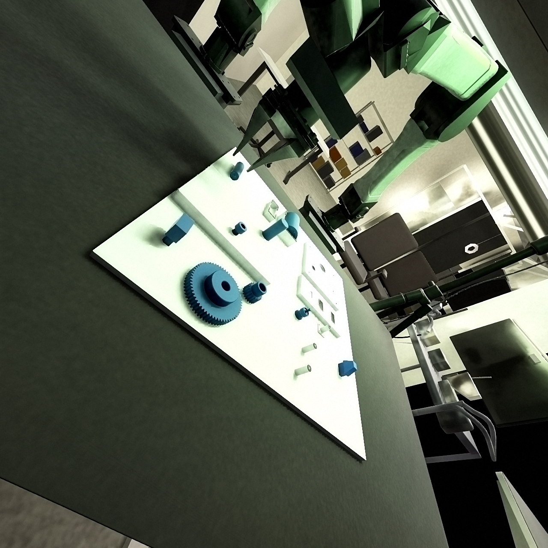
How far is the large blue gear located at (222, 296) from me, looking through this camera? A rough figure will do. Write numbers in words. Answer: twenty-two centimetres
Find out if the surface at (320, 2) is farther than 39 centimetres from the camera
Yes or no? Answer: no
For this image, determine the depth of the light stand located at (420, 294). A rough figure will do. Write numbers in words. Answer: seventy-three centimetres
